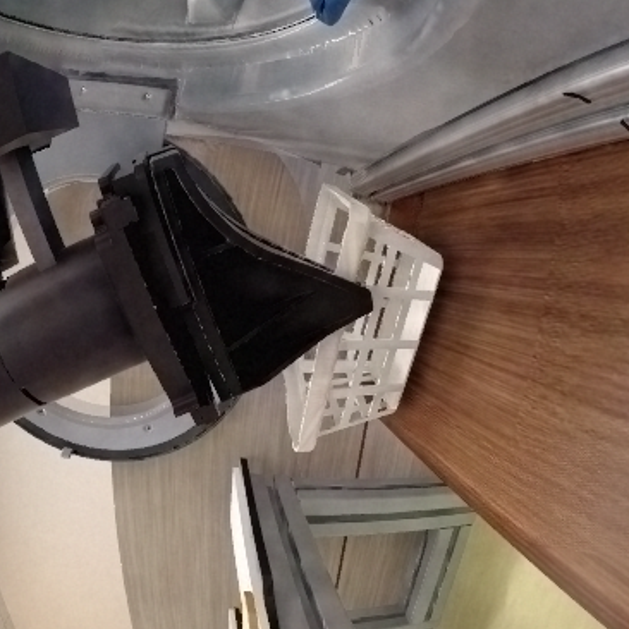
### distance from camera to point (428, 275)?
0.237 meters

### Please determine how far apart point (397, 284) and point (268, 294) are.
0.130 meters

### Point (268, 294) or point (593, 499), farther from camera?
point (268, 294)

### Is the distance from the camera to point (128, 280) smaller than the distance from the camera to the white plastic basket at (416, 272)? Return a boolean.
true

### camera to point (397, 284) distance pls
0.282 meters

### Distance from point (128, 280) to the white plastic basket at (416, 272)?
0.147 meters

### Length of the straight line joining point (428, 275) and point (593, 499)?
0.155 meters

